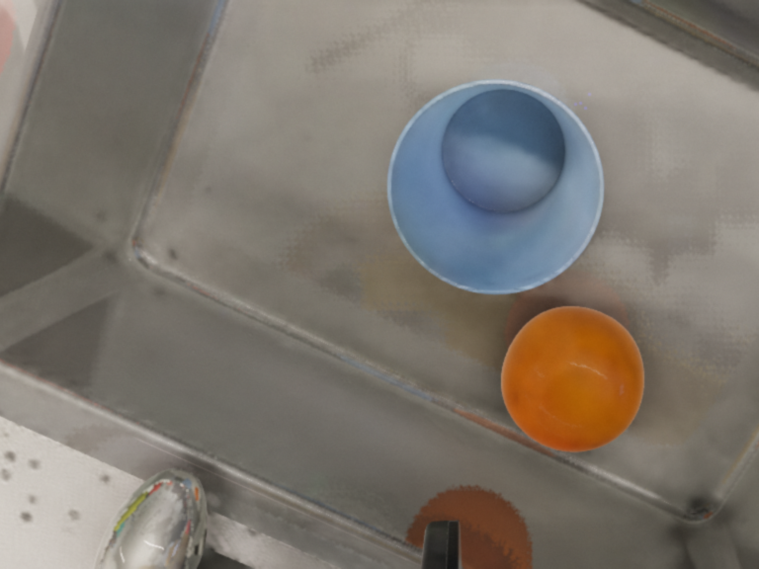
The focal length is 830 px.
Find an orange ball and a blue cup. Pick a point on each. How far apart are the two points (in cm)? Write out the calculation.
Orange ball: at (570, 397), depth ≈ 22.9 cm
Blue cup: at (510, 180), depth ≈ 25.0 cm
Offset in the image plane ≈ 6.4 cm
Depth offset = 25.0 − 22.9 = 2.1 cm
Distance = √(offset in the image plane² + depth offset²) = √(6.4² + 2.1²) = 6.7 cm
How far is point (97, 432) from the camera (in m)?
0.205
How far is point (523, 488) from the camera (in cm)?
25.3
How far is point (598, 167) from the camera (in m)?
0.183
